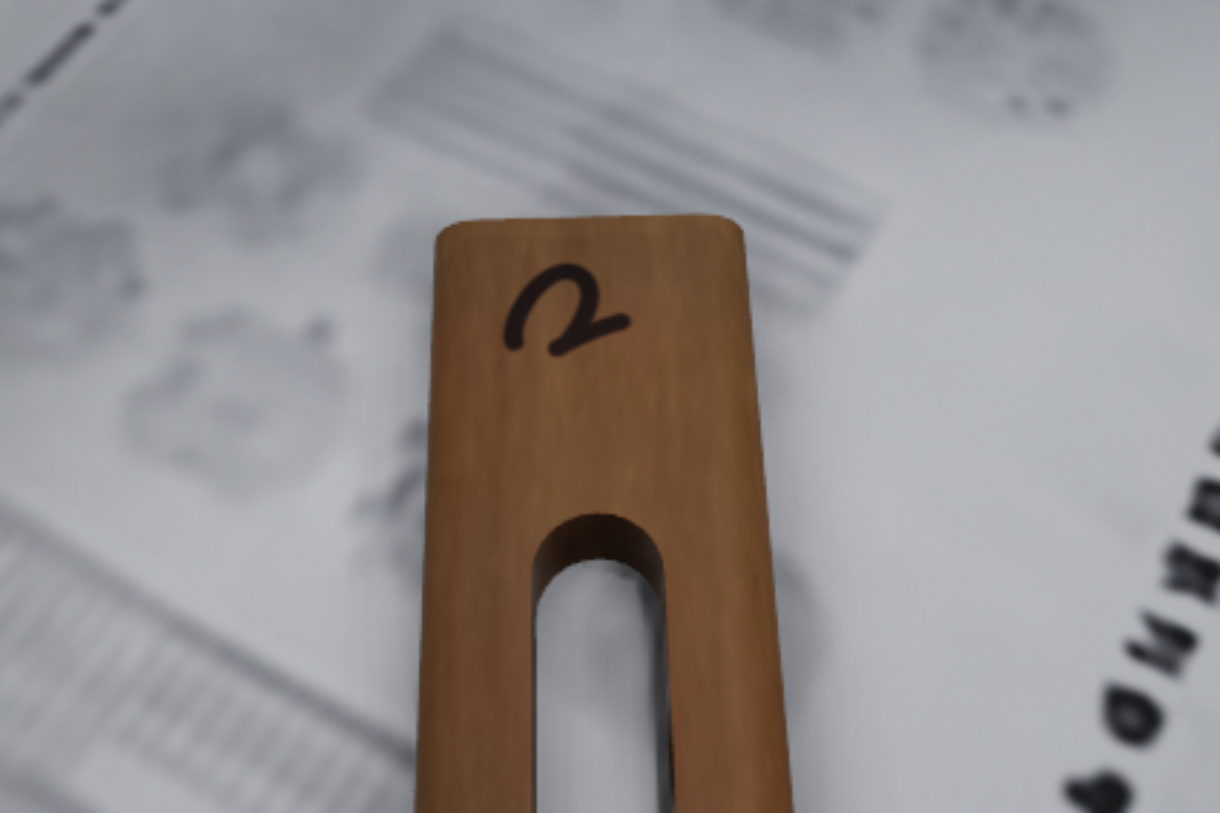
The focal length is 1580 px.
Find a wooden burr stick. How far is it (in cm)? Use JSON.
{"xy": [624, 463], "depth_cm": 13.0}
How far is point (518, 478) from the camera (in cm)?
13.0
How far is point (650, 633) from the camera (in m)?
0.133
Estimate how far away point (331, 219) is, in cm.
15.6
